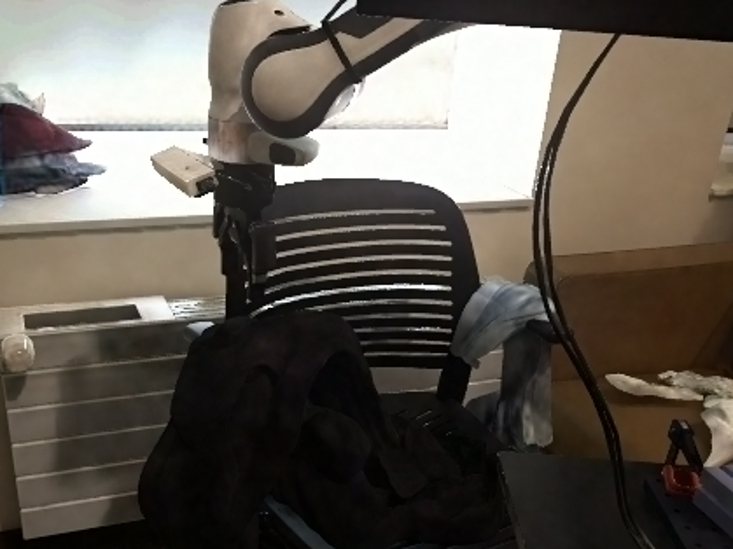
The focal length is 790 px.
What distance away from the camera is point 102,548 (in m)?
1.68

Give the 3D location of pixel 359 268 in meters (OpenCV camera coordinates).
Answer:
(-0.013, -0.010, 1.371)

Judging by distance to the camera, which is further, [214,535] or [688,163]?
[688,163]

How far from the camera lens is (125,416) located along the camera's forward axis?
1458 millimetres

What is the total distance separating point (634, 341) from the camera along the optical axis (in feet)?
5.74

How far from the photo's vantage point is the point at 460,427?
142.4 centimetres

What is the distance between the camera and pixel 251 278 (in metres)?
0.96

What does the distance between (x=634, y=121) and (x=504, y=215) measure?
0.37m

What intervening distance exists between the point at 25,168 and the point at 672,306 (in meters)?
1.38

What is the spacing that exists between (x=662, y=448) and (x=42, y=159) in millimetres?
1289

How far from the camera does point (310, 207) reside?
131.5 centimetres

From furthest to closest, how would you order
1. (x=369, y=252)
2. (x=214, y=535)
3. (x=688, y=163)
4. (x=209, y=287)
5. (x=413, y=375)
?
(x=688, y=163) > (x=413, y=375) > (x=209, y=287) > (x=369, y=252) > (x=214, y=535)

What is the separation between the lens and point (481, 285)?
1395 mm

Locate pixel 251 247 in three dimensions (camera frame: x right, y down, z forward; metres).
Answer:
(-0.141, -0.033, 0.955)

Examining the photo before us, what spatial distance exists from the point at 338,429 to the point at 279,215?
37.3 centimetres

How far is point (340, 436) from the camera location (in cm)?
108.3

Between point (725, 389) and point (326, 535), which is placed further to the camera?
point (725, 389)
